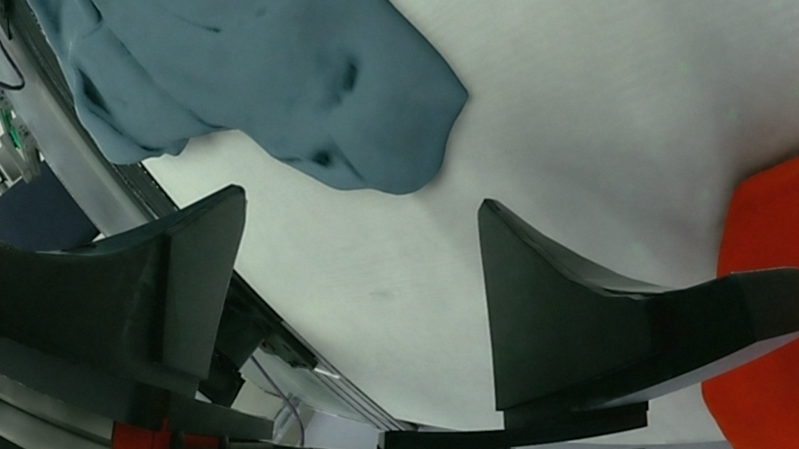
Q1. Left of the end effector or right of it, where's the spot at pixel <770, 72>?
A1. Right.

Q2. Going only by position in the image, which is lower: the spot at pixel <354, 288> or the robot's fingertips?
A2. In the image, the spot at pixel <354, 288> appears lower than the robot's fingertips.

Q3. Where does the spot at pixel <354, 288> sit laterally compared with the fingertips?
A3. Left 1 centimetre.

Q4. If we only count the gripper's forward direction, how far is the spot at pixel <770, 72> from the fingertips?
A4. About 1 centimetre.

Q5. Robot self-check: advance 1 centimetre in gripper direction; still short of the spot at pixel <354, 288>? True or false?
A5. True.

